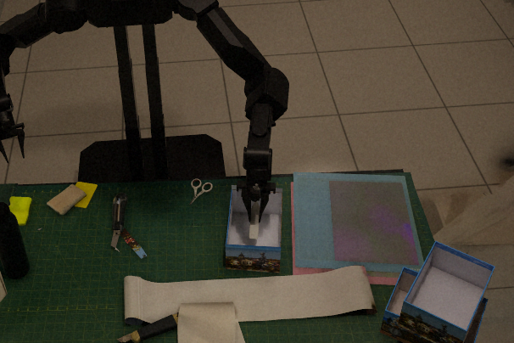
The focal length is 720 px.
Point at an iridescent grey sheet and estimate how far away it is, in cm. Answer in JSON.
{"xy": [372, 227], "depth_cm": 201.5}
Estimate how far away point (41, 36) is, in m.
2.274
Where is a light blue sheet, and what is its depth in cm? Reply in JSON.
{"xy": [318, 216], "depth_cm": 205.7}
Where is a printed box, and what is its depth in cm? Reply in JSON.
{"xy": [444, 296], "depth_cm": 172.6}
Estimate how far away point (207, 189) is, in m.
2.162
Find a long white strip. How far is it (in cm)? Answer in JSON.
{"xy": [148, 303], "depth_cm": 183.9}
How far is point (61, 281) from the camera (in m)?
1.923
